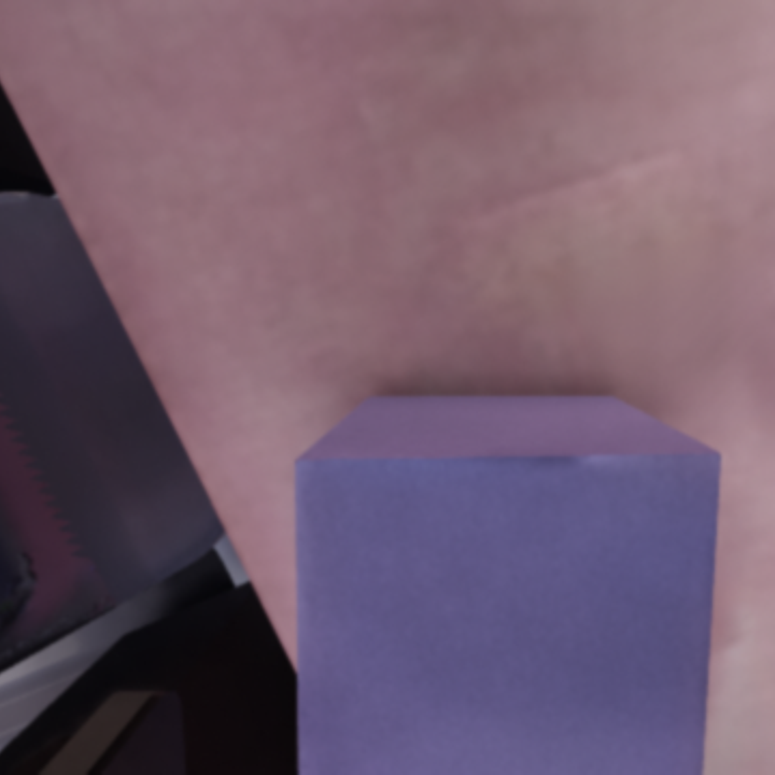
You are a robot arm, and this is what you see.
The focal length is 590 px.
Query: Say whether the arm needs to shift left or right to align with the point at x=63, y=87.
Result: left
Query: What's the forward offset of the point at x=487, y=560 from the fingertips along the tool axis?
Result: about 1.2 cm
Query: how far to strafe and how far to raise or lower to aim at the point at x=487, y=560
Result: 0.1 cm left / 1.9 cm up
Query: From the fingertips, how far forward (along the gripper axis) is the point at x=63, y=87?
Result: about 8.3 cm
